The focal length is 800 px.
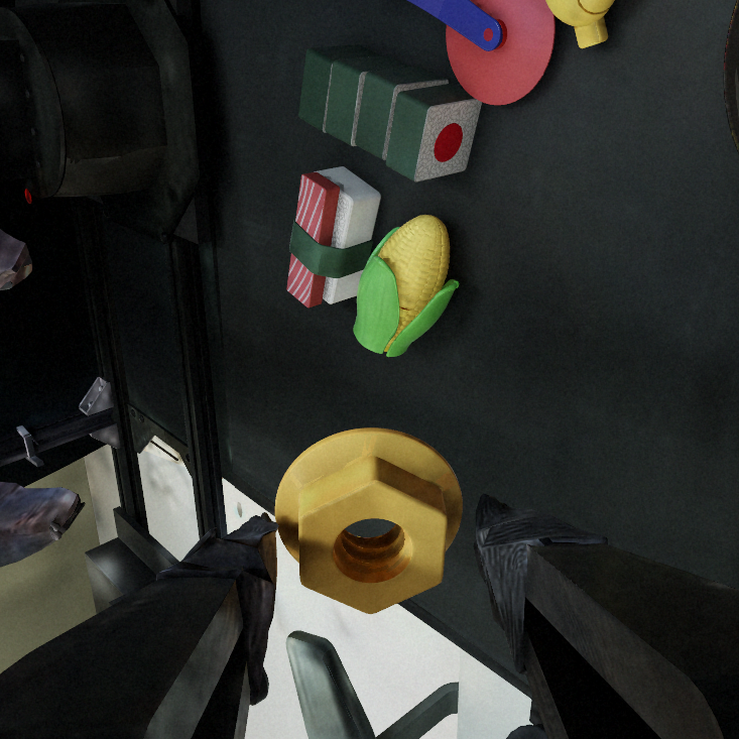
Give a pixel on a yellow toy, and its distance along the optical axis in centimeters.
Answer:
[372,476], 13.2 centimeters

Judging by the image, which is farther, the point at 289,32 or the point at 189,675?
the point at 289,32

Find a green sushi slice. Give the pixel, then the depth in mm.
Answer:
[441,130], 369 mm

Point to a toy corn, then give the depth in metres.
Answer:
(372, 286), 0.409 metres

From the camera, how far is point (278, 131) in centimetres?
50.1

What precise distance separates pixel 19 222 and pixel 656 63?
23.52 inches

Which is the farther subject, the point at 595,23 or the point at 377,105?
the point at 377,105

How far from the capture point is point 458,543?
49.1 centimetres

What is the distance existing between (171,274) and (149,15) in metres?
0.189

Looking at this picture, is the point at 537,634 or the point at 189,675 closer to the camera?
the point at 189,675

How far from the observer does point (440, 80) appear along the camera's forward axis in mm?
384

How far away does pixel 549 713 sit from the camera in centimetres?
11.7

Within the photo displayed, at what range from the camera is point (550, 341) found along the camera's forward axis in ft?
1.283

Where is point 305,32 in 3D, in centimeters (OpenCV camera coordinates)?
(-3.6, -19.2, 45.5)

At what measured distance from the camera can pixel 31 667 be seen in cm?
8.5

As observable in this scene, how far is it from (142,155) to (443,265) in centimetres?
26.1

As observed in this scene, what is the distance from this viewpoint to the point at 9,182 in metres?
0.721

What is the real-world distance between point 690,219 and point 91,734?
307 mm

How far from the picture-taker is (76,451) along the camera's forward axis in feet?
2.740

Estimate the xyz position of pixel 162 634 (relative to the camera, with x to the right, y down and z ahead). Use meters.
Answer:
(-0.024, 0.031, 0.093)
